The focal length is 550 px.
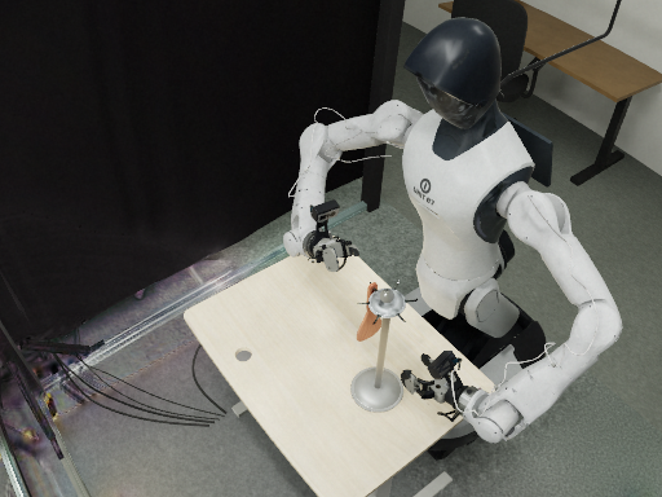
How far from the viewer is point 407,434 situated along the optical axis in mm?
1424

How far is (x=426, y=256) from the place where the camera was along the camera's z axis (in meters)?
1.563

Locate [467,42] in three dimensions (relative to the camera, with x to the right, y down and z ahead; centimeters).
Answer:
(25.6, -40.9, 101.8)

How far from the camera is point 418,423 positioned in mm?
1445

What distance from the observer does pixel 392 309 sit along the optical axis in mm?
1225

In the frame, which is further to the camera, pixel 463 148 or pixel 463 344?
pixel 463 344

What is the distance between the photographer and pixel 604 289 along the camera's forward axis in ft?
3.528

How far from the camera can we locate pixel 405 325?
168.5 cm

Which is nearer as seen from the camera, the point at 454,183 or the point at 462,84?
the point at 462,84

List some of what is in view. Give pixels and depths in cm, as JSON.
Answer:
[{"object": "silver metal utensil stand", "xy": [374, 395], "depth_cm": 149.4}]

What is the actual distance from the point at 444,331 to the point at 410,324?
435 millimetres

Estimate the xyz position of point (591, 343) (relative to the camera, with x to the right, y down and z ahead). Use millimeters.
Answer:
(529, 197, 1034)

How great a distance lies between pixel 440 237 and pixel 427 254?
120 mm

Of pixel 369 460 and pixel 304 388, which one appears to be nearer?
pixel 369 460

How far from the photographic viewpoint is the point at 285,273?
183.9 centimetres

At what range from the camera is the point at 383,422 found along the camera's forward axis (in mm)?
1451

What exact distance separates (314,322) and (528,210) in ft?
2.587

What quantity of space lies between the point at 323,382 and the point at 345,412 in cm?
11.3
